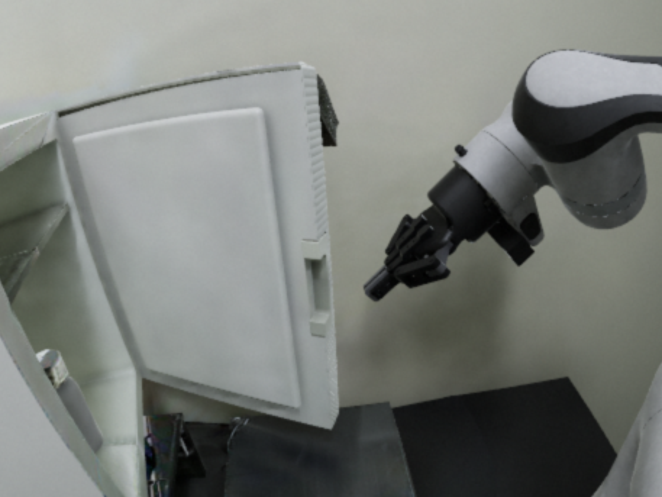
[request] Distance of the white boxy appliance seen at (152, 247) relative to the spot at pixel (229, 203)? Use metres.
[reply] 0.131 m
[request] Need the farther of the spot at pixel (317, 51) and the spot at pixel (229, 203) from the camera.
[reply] the spot at pixel (317, 51)
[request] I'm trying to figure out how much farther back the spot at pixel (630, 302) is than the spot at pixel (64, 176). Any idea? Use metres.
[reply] 0.380 m
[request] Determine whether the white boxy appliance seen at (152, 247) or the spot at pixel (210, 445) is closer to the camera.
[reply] the white boxy appliance seen at (152, 247)
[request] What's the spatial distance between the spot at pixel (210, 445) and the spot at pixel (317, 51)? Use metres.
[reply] 0.710 m
